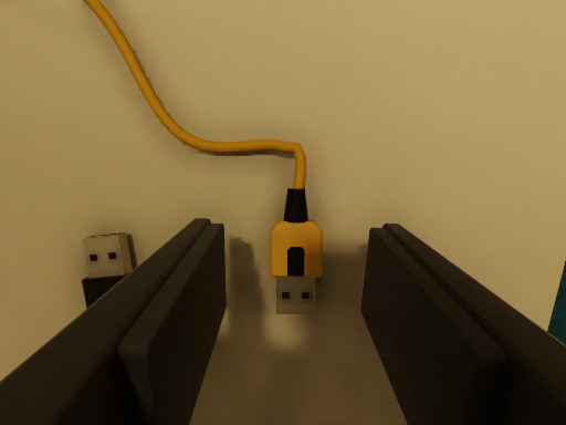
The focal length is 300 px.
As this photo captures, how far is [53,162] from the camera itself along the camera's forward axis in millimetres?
95

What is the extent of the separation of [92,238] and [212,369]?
0.189ft

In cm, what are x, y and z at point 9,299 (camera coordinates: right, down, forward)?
(-9.1, 2.9, 10.1)

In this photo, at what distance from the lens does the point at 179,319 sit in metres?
0.040

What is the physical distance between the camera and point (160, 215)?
0.097 meters

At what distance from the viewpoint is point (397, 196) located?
0.095 metres

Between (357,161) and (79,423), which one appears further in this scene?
(357,161)

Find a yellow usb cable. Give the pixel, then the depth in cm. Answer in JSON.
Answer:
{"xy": [211, 148], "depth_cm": 9.0}

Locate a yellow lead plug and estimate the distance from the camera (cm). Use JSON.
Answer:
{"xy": [299, 256], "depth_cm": 9.0}

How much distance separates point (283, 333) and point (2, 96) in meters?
0.116

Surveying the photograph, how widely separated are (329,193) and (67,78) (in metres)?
0.088

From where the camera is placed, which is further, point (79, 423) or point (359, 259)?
point (359, 259)

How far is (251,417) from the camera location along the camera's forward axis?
0.343 ft

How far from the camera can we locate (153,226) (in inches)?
3.83

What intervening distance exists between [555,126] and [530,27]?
1.20 inches

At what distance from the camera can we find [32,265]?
0.326 ft

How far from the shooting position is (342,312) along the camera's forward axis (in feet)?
0.327

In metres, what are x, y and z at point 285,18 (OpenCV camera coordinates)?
(0.001, -0.058, 0.090)
